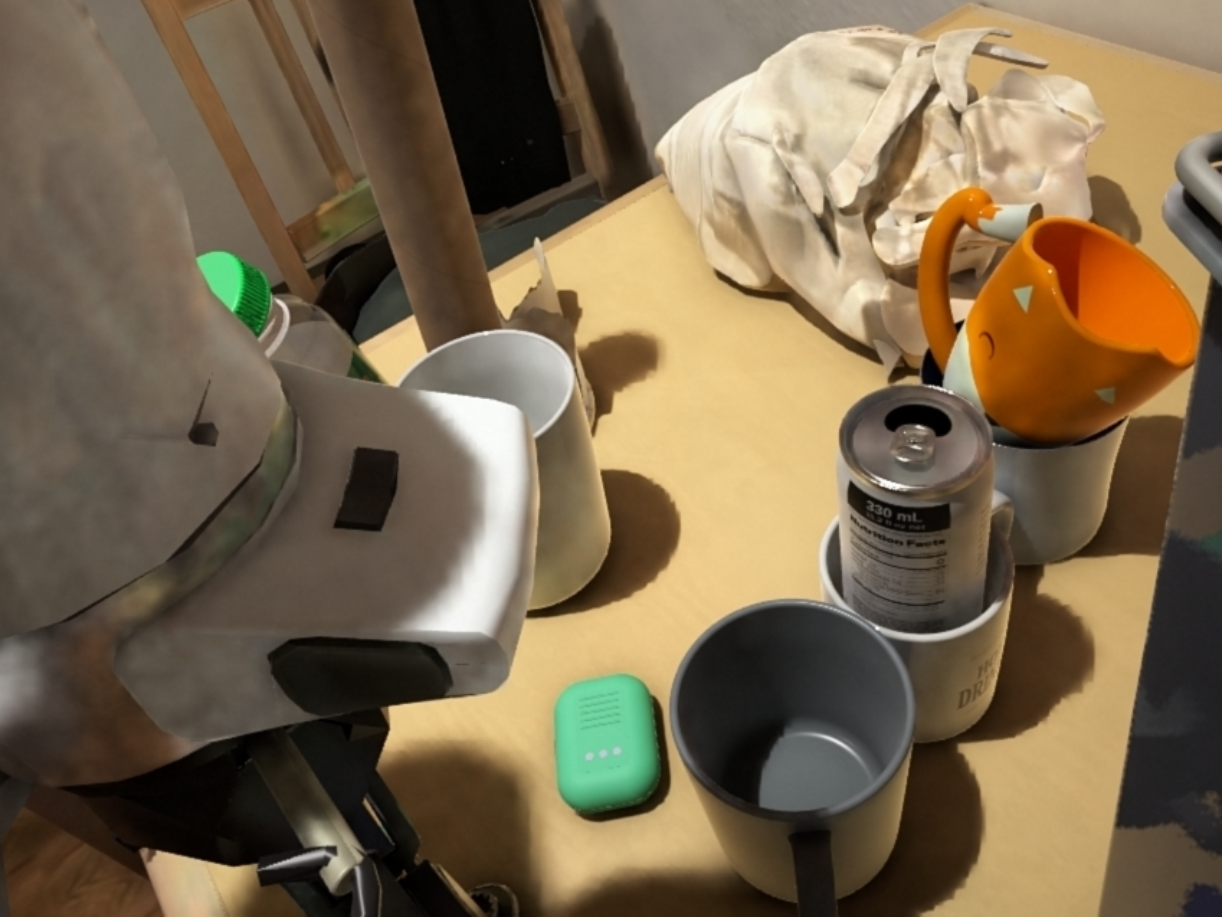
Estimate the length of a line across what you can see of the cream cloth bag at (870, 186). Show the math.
Actual span ≈ 23.2 cm
Edge pixels: (744, 286), (1035, 56)
Span in the image = √((1035 - 744)² + (286 - 56)²) = 371 px
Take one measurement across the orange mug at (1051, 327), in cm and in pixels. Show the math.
Actual span ≈ 12.1 cm
Edge pixels: (939, 205), (1130, 413)
Span in the image = √((1130 - 939)² + (413 - 205)²) = 282 px
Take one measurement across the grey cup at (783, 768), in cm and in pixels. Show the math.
Actual span ≈ 11.3 cm
Edge pixels: (763, 890), (811, 600)
Span in the image = √((811 - 763)² + (890 - 600)²) = 294 px
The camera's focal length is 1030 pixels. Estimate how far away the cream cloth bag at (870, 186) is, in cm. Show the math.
Depth = focal length · actual span / span in the image = 1030 · 23.2 / 371 = 64.4 cm
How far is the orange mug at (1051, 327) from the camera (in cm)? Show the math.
Depth = focal length · actual span / span in the image = 1030 · 12.1 / 282 = 44.2 cm
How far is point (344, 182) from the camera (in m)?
1.303
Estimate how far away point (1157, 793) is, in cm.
21.1
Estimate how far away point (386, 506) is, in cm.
20.3
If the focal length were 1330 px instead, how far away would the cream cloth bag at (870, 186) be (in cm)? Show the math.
Depth = focal length · actual span / span in the image = 1330 · 23.2 / 371 = 83.2 cm
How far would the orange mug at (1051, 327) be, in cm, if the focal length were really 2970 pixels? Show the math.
Depth = focal length · actual span / span in the image = 2970 · 12.1 / 282 = 127.4 cm
